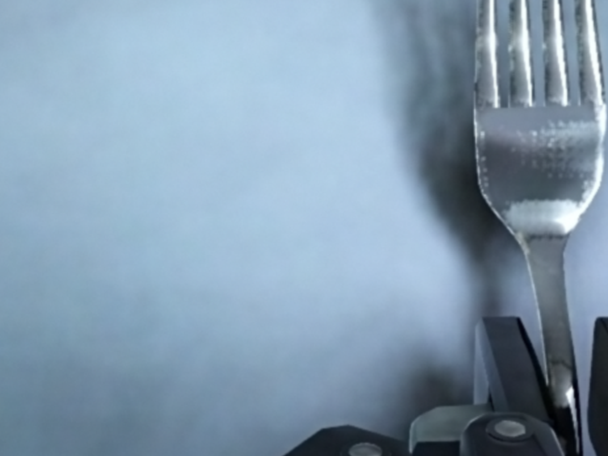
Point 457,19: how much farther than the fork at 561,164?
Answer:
3.1 cm.
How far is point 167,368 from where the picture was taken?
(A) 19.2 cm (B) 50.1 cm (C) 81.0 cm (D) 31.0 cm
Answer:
A
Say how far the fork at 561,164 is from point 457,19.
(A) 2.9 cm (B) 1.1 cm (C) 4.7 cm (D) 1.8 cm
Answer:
C
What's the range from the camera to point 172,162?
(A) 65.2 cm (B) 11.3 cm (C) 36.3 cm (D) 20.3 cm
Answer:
D
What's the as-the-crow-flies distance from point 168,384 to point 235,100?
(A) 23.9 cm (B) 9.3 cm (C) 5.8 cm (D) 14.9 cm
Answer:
C
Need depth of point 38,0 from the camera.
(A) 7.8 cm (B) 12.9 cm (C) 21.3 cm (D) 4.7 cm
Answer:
C
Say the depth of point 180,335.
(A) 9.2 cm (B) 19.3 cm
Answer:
B
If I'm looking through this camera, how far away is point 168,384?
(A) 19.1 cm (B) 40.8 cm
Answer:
A
